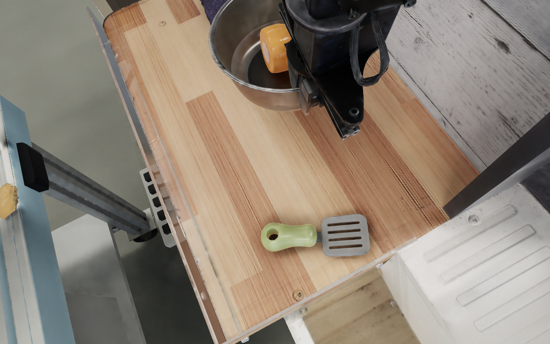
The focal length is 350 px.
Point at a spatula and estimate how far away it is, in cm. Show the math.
Pixel: (292, 232)
Opposite edges: (262, 244), (368, 233)
Apparent span = √((368 − 262)² + (244 − 233)²) = 107 px
True span ≈ 8.4 cm
Depth = focal length × true span ÷ apparent span = 350 × 8.4 ÷ 107 = 27.5 cm
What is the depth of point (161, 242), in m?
0.845
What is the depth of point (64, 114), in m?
1.035
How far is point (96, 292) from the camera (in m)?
0.621
